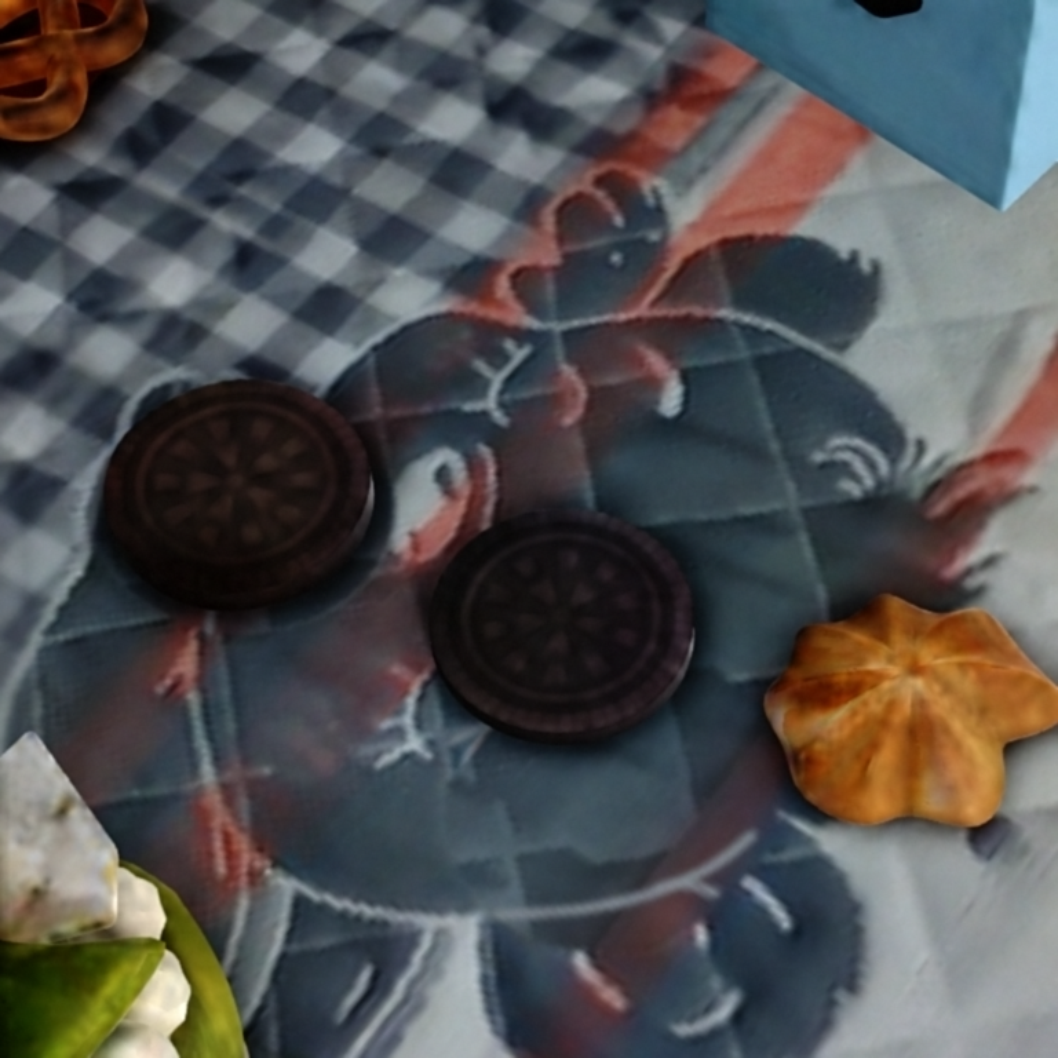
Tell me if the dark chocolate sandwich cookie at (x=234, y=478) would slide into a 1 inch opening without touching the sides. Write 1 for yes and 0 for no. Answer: 0
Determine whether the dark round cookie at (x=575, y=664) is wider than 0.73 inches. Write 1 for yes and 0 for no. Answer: 1
